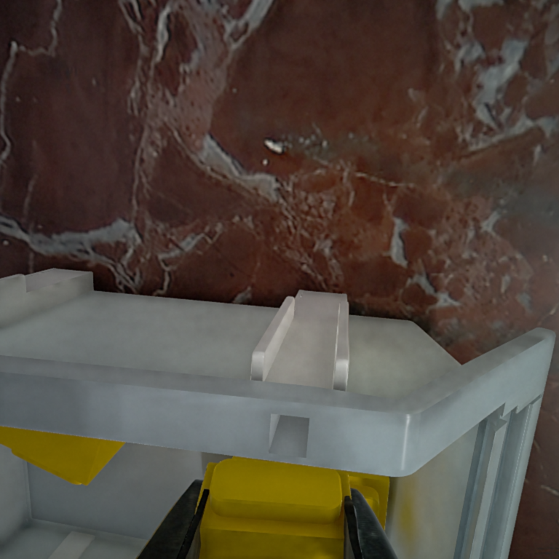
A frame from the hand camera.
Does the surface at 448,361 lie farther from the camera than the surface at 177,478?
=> No.
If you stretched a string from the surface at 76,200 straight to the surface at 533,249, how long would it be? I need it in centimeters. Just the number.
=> 14.9
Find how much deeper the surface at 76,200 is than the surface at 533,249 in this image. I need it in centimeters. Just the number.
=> 2.1
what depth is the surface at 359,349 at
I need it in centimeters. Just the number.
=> 10.5
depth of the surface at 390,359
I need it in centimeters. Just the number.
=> 10.0
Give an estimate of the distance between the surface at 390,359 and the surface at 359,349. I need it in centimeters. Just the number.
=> 0.8
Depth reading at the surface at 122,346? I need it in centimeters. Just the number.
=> 10.1
